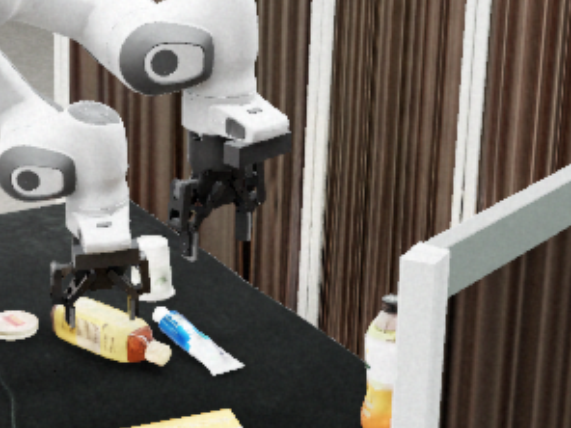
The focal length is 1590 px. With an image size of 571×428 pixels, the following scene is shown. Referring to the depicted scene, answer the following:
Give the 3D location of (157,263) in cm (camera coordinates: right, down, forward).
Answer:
(-20.8, 8.0, 257.2)

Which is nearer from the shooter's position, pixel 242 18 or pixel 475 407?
pixel 475 407

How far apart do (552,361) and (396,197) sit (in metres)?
1.905

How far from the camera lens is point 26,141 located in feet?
6.936

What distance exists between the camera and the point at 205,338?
2408mm

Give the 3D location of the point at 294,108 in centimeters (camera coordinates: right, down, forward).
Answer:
(1.7, -20.3, 307.5)

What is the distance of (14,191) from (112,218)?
0.139 metres

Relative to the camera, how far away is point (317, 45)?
3.021 metres

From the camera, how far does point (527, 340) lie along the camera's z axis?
0.932 m

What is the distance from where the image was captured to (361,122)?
2.946m

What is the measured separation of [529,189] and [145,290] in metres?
1.419

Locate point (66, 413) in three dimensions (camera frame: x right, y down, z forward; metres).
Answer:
(-0.306, 0.279, 2.222)

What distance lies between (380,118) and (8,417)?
98.5 cm

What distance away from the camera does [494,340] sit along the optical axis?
2.944 ft

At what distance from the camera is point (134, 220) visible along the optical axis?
9.573ft

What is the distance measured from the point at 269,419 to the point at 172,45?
25.85 inches

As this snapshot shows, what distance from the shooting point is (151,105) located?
302.0 cm

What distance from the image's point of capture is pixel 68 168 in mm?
2114

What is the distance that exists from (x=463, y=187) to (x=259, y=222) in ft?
2.015
